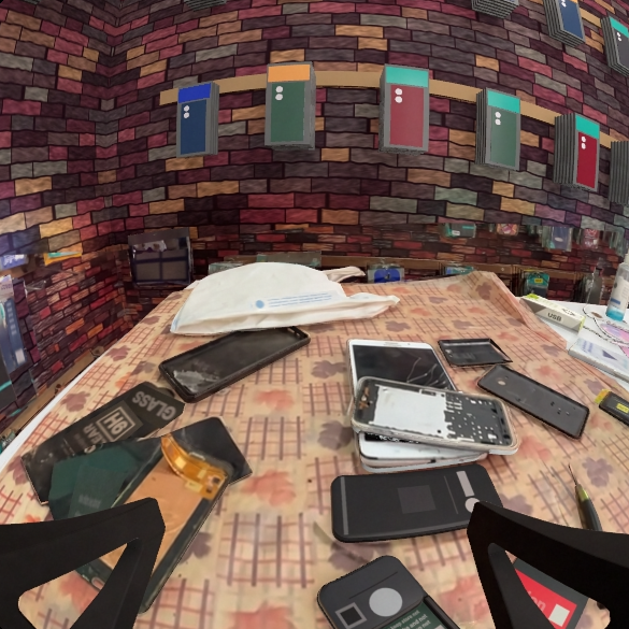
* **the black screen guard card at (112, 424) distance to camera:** 23 cm
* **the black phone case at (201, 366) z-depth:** 33 cm
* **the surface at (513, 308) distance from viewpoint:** 47 cm
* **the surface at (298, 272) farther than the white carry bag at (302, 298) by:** 9 cm
